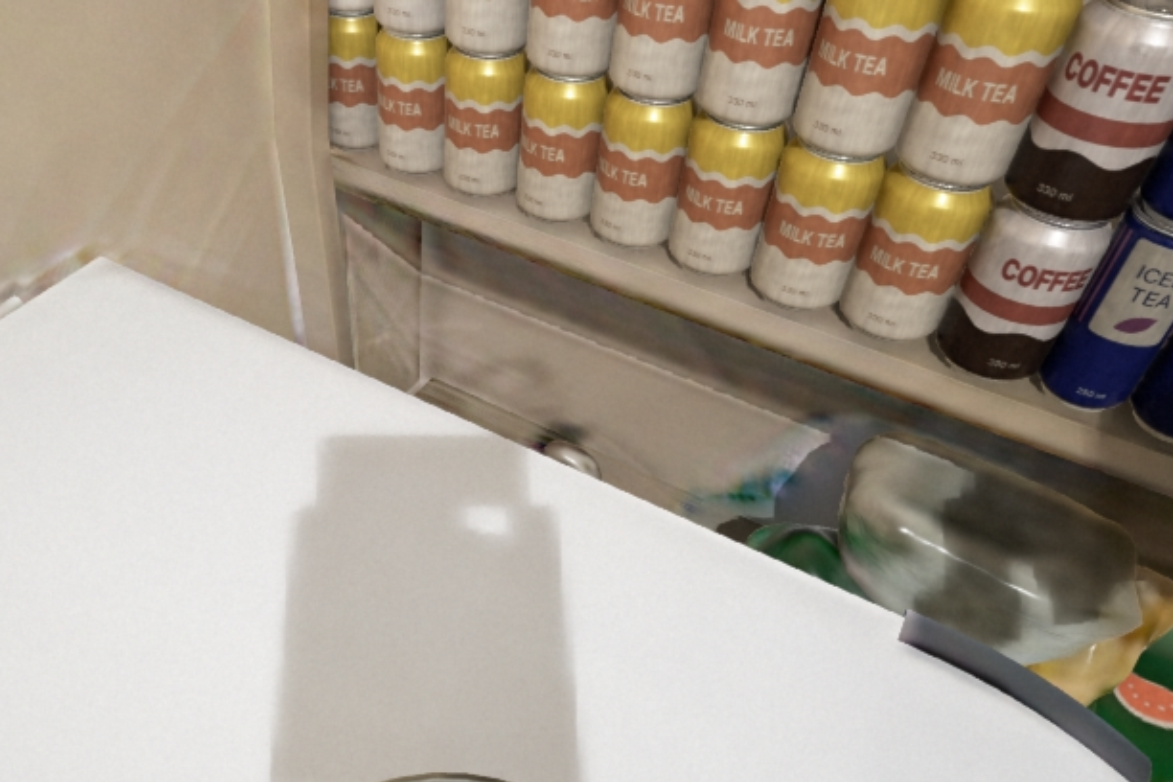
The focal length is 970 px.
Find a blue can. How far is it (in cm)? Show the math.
Location: (1131, 334)
Edge pixels: (1073, 409), (1171, 228)
Size in the image = sqrt((1171 - 1073)**2 + (409 - 228)**2) = 206 px
Actual size ~ 12.6 cm
Depth = focal length * actual size / size in the image = 970 * 12.6 / 206 = 59.3 cm
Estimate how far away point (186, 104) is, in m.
0.74
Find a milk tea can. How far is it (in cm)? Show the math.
Location: (968, 98)
Edge pixels: (928, 55), (1036, 104)
Size in the image = sqrt((1036 - 928)**2 + (104 - 55)**2) = 119 px
Actual size ~ 6.4 cm
Depth = focal length * actual size / size in the image = 970 * 6.4 / 119 = 52.2 cm
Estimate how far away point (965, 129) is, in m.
0.55
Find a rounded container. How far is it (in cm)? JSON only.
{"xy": [1011, 587], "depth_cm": 74.8}
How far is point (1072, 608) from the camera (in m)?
0.74
